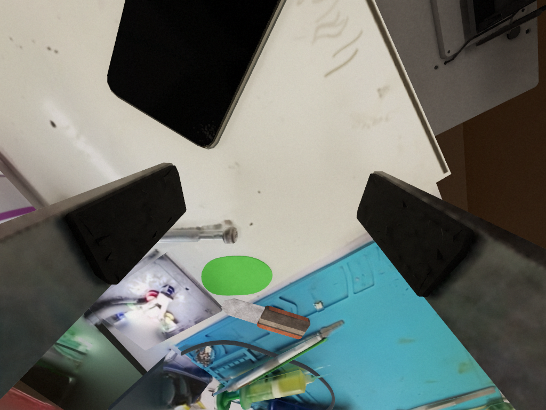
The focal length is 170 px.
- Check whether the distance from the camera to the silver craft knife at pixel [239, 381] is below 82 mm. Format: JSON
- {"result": false}
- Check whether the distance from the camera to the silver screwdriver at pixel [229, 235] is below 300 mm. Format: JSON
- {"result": true}
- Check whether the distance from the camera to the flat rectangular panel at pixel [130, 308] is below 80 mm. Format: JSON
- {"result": false}
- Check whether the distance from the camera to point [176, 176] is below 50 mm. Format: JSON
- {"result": false}
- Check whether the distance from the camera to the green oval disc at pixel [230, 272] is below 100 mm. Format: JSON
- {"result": false}
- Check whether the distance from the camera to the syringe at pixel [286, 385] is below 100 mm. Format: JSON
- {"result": false}
